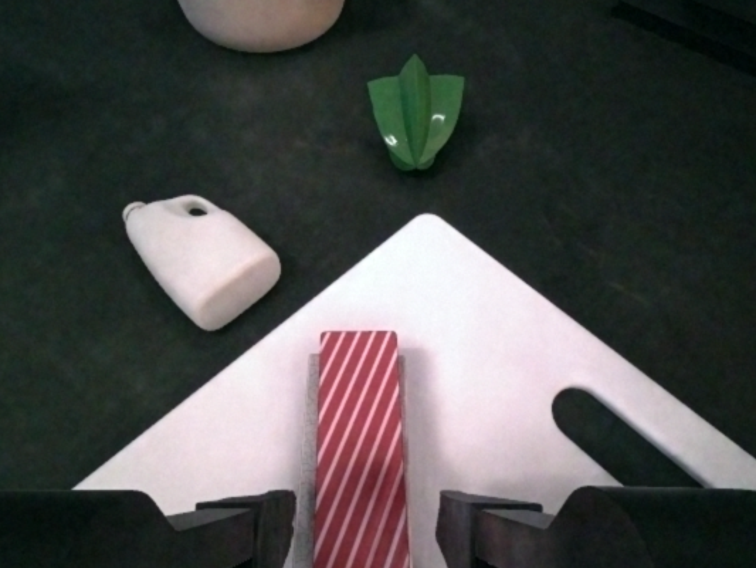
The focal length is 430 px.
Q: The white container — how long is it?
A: About 6.0 cm
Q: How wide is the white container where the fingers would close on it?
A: About 4.0 cm
